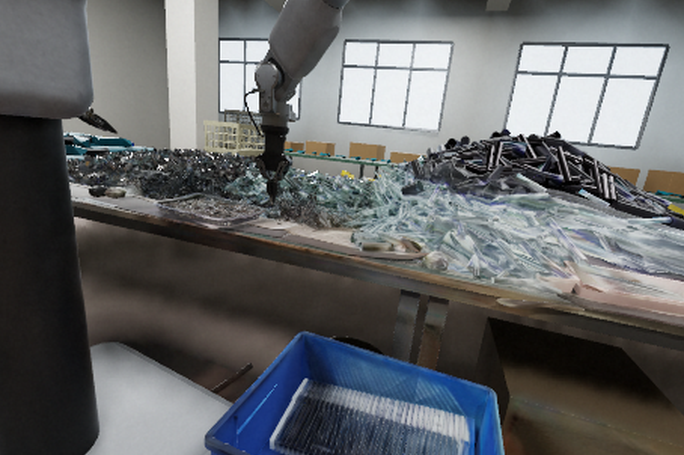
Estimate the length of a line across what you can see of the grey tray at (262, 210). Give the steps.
Physical span ≈ 26.2 cm
Edge pixels: (167, 199), (257, 219)
Span in pixels = √((257 - 167)² + (219 - 199)²) = 92 px
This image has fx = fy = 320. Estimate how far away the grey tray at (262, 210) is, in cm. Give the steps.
Depth = focal length · physical span / span in pixels = 320 · 26.2 / 92 = 91.1 cm
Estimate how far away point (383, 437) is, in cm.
57.5
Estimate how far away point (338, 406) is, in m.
0.633
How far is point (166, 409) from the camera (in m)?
0.632
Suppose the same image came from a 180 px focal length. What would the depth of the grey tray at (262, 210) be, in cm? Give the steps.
Depth = focal length · physical span / span in pixels = 180 · 26.2 / 92 = 51.3 cm
